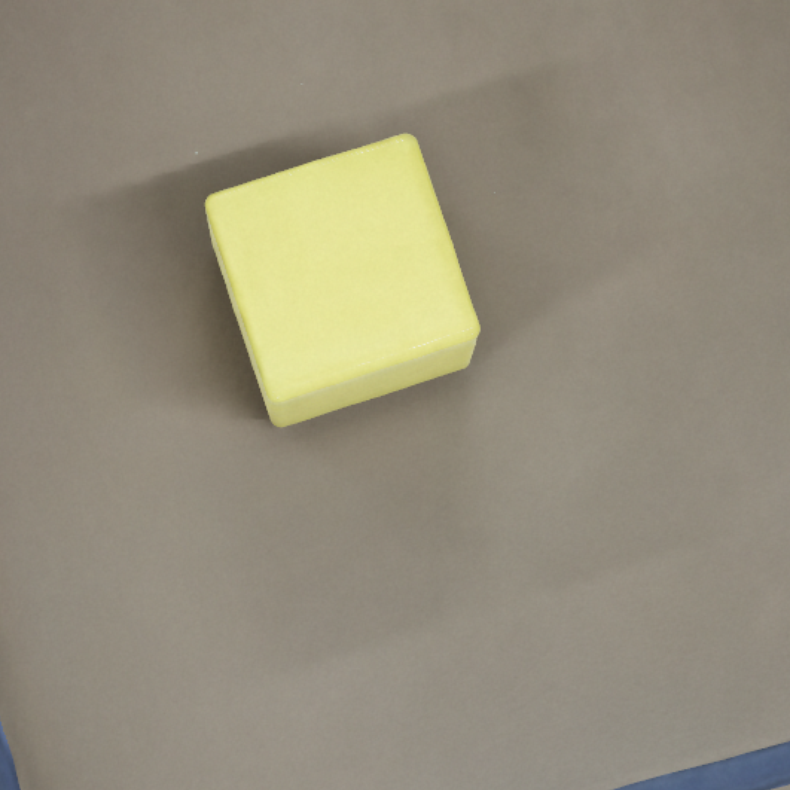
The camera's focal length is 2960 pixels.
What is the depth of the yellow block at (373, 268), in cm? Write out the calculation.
True size ≈ 5.1 cm
Edge pixels: (235, 314), (452, 243)
Size in the image = √((452 − 235)² + (314 − 243)²) = 228 px
Depth = focal length × true size / size in the image = 2960 × 5.1 / 228 = 66.2 cm
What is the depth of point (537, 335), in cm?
70.6
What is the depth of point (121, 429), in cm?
69.7
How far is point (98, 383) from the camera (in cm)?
69.8
